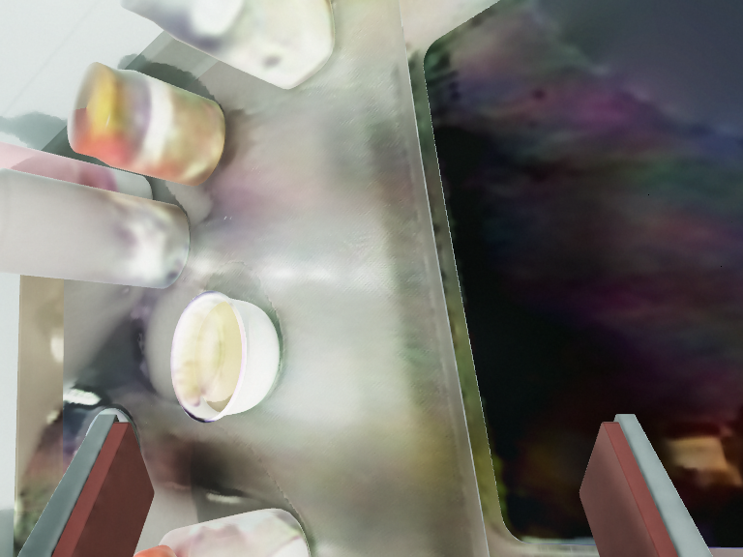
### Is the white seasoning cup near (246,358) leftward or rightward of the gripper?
left

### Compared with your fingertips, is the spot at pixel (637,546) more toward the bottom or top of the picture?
bottom

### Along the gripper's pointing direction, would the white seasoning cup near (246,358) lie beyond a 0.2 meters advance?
yes

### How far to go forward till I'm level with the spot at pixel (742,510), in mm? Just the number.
91

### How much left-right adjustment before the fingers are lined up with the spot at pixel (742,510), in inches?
7.0 to the right

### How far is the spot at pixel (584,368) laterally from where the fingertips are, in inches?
4.9 to the right

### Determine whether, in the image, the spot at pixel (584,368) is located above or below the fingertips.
above

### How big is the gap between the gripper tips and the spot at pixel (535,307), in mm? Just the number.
265

